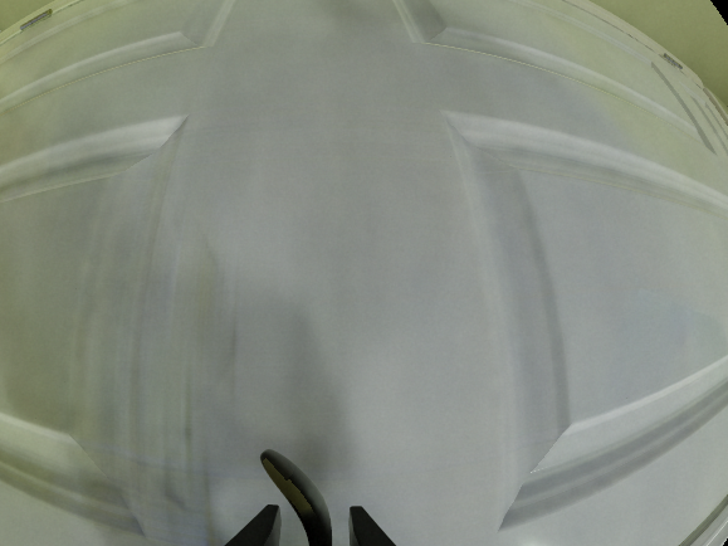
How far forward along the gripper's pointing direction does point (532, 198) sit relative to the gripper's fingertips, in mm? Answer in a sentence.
In the pointing direction, the distance still to close between the jaws and point (532, 198) is 104mm.

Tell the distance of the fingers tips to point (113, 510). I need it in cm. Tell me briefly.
Straight-line range from the fingertips to point (113, 510): 11.7cm.

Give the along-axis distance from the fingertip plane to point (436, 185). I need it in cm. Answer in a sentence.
Measured along the approach axis, the fingertips are short of point (436, 185) by 10.4cm.

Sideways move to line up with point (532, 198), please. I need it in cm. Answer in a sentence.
The side-to-side move that centers the gripper on point (532, 198) is 13.3cm to the right.

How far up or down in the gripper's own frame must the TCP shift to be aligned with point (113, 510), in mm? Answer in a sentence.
The gripper's vertical error to point (113, 510), expressed in its own frame, is 45mm down.

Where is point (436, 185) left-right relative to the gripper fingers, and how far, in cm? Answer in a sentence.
Relative to the jaws, the side-to-side position of point (436, 185) is 6.6cm to the right.

